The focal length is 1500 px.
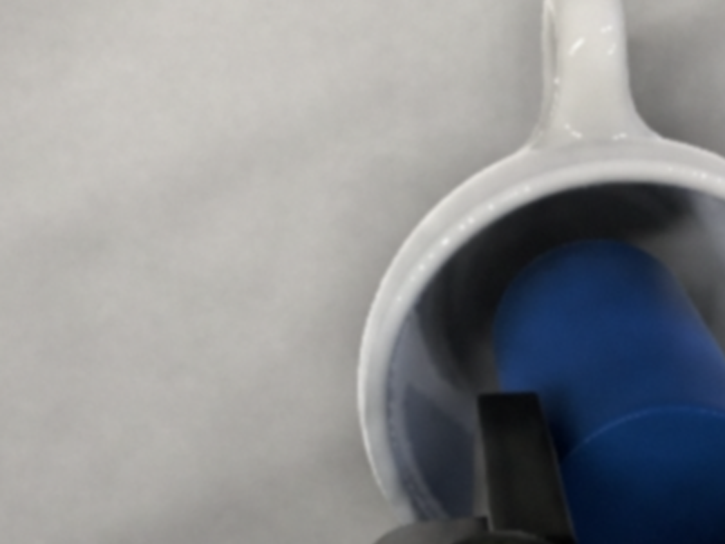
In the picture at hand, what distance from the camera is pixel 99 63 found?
220mm

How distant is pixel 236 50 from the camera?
0.720 ft

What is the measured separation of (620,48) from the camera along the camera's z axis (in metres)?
0.178

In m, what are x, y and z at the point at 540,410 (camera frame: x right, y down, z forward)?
(0.019, 0.015, 0.161)

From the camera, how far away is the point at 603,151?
17.6 cm

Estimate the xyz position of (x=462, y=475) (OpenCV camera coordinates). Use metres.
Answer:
(0.014, 0.028, 0.208)

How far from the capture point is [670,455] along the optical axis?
157 millimetres

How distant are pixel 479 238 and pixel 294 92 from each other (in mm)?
35

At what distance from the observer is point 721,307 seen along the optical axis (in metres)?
0.218

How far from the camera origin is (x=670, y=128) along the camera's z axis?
223mm

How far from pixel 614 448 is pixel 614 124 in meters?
0.044

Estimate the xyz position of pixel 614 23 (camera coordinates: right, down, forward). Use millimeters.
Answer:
(30, -29, 178)

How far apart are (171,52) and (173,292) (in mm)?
37

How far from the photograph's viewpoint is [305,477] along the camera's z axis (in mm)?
241

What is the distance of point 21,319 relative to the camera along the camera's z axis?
233mm
